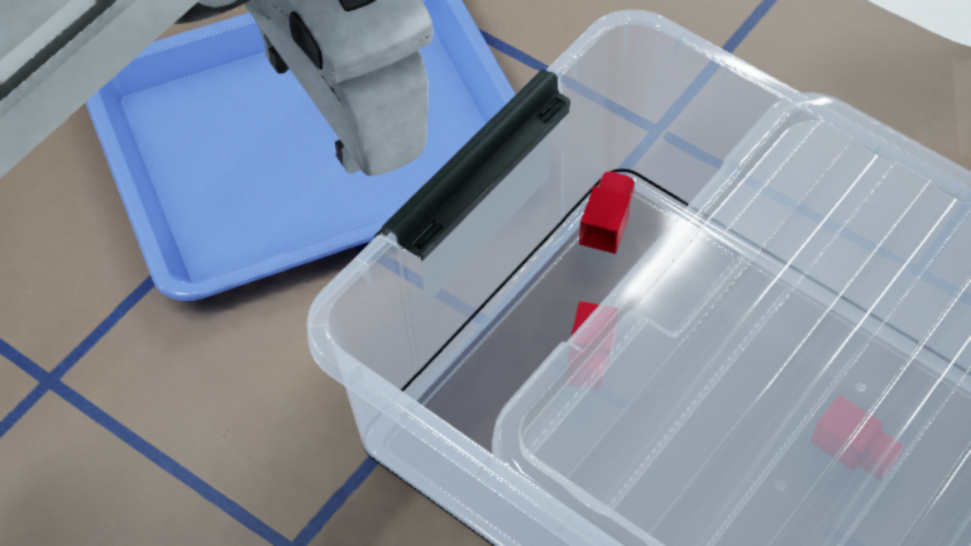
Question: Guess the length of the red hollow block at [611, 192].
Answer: ~0.06 m

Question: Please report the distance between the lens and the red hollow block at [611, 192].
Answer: ~1.33 m

